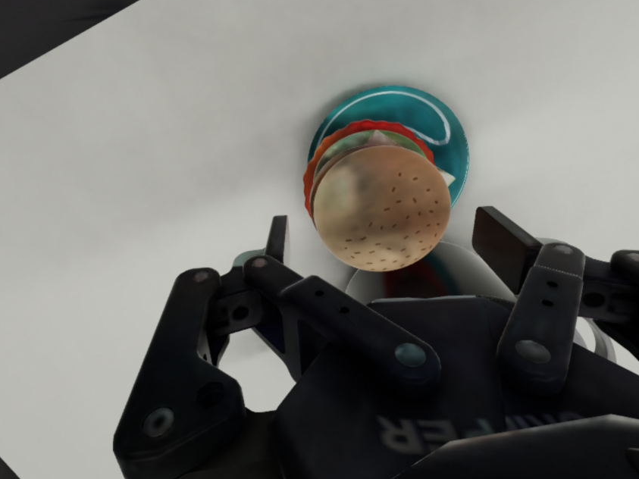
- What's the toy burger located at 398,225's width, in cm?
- 6.5 cm
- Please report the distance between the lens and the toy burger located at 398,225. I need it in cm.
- 15.5 cm
